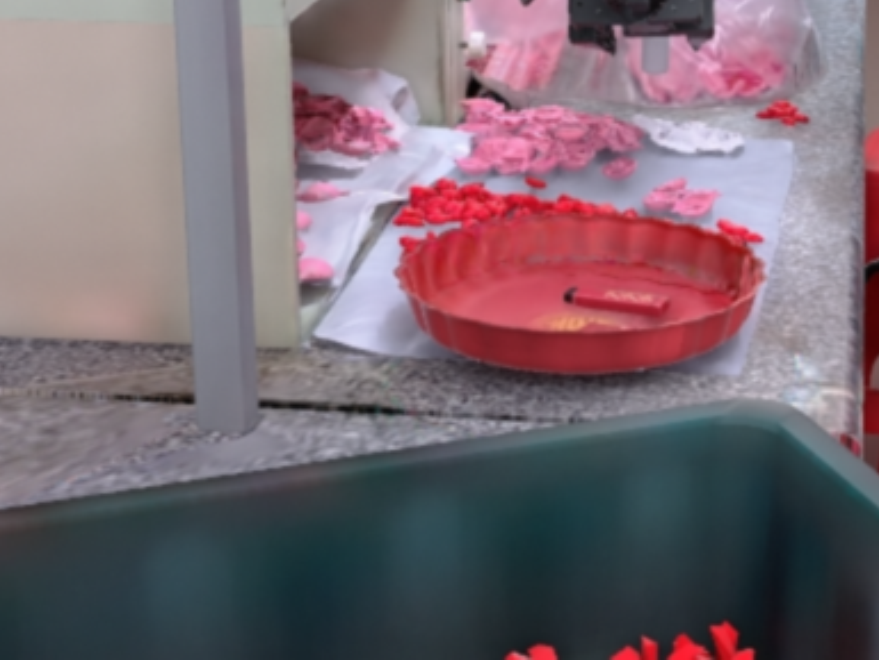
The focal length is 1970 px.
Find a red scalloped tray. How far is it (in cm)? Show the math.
Pixel: (510, 309)
Endpoints: (406, 293), (755, 293)
Size in the image = 755 - 406 = 349 px
Physical size ≈ 24.3 cm
Distance = focal length × physical size / size in the image = 1970 × 24.3 / 349 = 137.2 cm
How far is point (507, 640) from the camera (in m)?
0.877
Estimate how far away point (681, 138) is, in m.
1.843
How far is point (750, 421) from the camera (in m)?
0.901
